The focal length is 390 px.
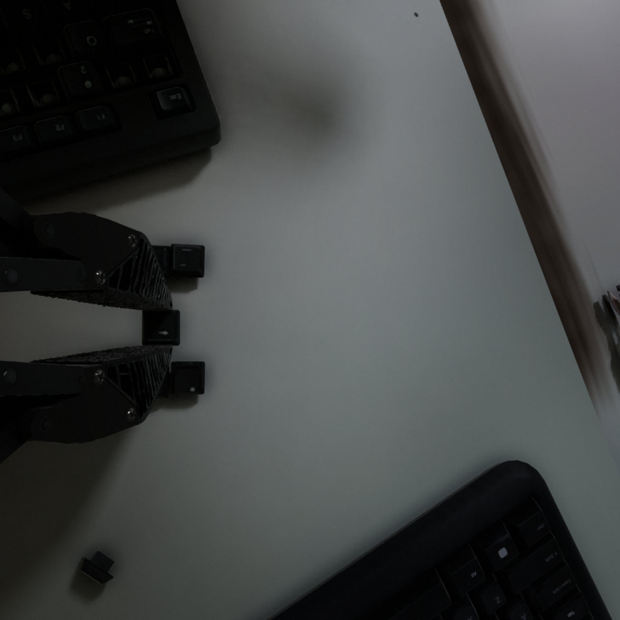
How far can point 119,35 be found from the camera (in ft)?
0.640

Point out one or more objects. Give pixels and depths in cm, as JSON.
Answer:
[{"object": "black keycap", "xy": [191, 378], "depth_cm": 20.9}]

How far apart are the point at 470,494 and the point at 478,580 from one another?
0.043 metres

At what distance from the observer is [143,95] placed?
198 millimetres

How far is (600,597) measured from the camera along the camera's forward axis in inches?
9.59

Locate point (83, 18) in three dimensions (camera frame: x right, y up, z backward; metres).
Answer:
(-0.111, 0.143, -0.195)

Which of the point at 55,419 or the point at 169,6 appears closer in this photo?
the point at 55,419

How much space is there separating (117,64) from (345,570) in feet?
0.966

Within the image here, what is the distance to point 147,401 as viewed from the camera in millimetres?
155

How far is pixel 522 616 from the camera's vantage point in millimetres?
221

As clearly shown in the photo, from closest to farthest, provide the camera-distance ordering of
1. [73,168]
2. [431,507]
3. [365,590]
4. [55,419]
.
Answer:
[55,419]
[73,168]
[365,590]
[431,507]

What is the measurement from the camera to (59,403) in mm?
108

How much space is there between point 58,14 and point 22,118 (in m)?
0.053

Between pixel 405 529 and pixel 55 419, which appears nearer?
pixel 55 419

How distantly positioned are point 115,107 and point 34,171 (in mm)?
50

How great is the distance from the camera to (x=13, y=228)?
99mm

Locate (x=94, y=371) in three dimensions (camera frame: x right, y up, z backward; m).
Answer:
(-0.068, -0.019, -0.122)

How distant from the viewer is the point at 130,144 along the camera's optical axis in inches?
7.70
